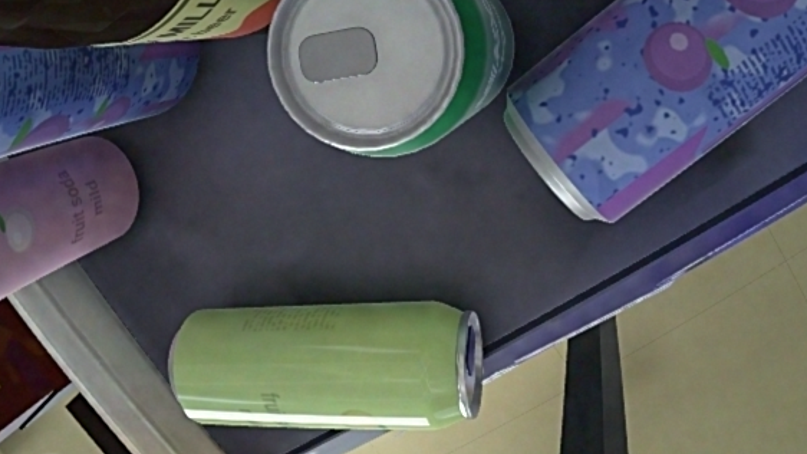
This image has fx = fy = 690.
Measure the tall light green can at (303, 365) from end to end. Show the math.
Real size ≈ 14.7 cm
Endpoints: (168, 365), (482, 365)
Size in the image = 482 - 168 = 314 px
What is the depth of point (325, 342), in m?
0.30
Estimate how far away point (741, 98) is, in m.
0.21
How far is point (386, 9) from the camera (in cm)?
17.8
